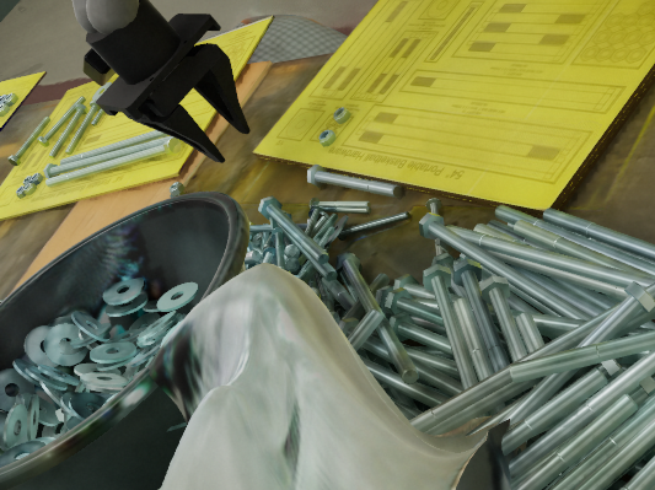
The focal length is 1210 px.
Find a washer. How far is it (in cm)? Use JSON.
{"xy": [168, 301], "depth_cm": 79.4}
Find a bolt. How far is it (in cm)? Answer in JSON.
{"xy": [495, 350], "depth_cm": 65.1}
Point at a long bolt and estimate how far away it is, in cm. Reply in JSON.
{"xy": [564, 222], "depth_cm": 74.2}
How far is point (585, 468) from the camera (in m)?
0.558
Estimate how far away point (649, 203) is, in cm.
73.1
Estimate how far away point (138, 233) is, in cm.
82.8
